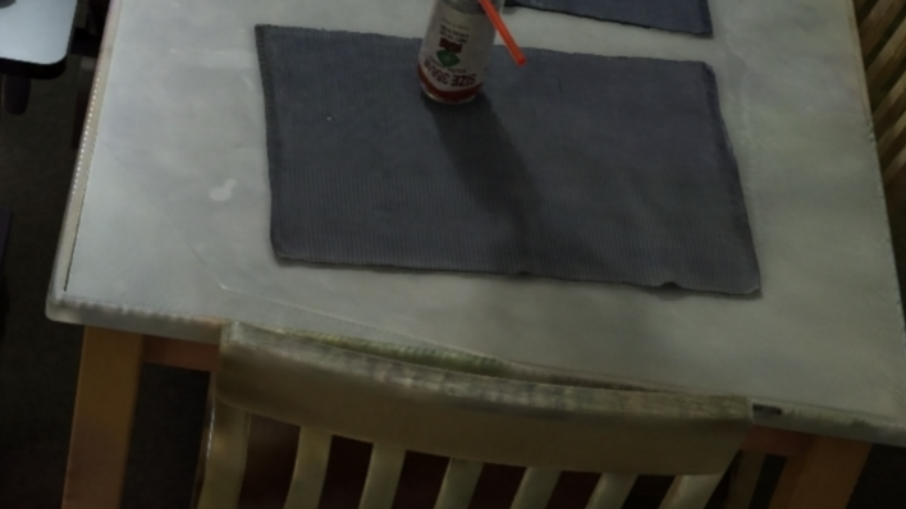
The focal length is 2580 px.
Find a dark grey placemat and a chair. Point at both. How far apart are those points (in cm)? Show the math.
Dark grey placemat: at (556, 163), depth ≈ 239.0 cm
Chair: at (320, 444), depth ≈ 205.4 cm
Difference across the image ≈ 30.7 cm
Depth difference = 239.0 − 205.4 = 33.6 cm
Distance = √(difference across the image² + depth difference²) = √(30.7² + 33.6²) = 45.5 cm
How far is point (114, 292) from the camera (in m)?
2.16
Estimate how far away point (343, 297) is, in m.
2.21
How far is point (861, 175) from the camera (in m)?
2.46
